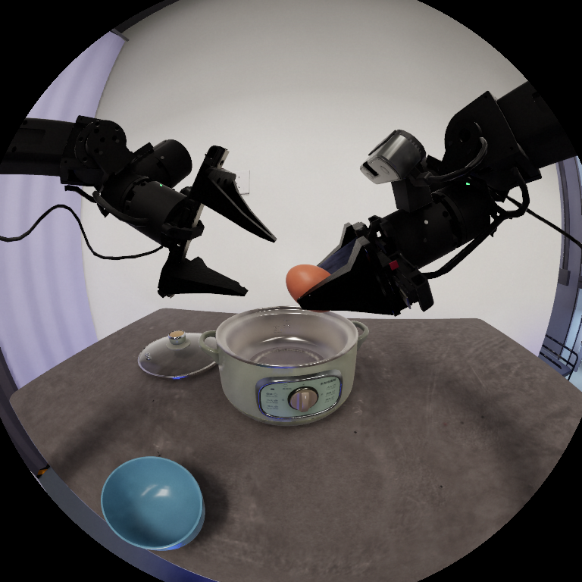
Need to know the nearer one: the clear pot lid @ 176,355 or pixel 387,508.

Pixel 387,508.

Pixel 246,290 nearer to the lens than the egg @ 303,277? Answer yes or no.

No.

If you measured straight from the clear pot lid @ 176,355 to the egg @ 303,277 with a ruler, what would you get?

40.3 cm.

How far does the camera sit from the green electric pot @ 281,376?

25.4 cm.

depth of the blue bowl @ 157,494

14.4 cm.

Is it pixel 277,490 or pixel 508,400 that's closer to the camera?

Pixel 277,490.

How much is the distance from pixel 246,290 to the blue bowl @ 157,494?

28.2 cm.

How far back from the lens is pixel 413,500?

14.4 cm.

